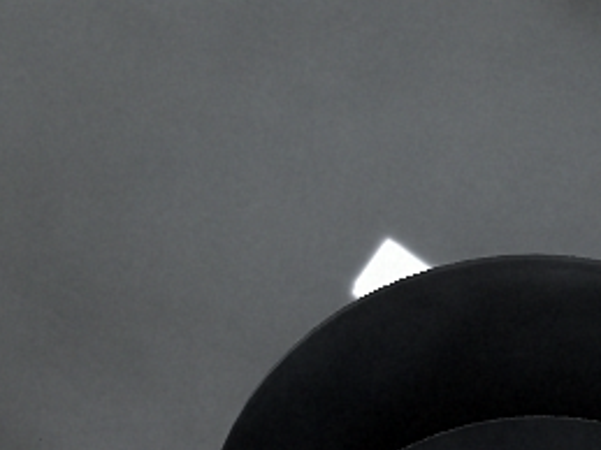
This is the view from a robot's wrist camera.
range to point (497, 400) (meters) = 0.115
straight-line distance point (479, 349) to point (411, 425) (meters) = 0.009
camera depth of point (319, 344) (meters) = 0.119
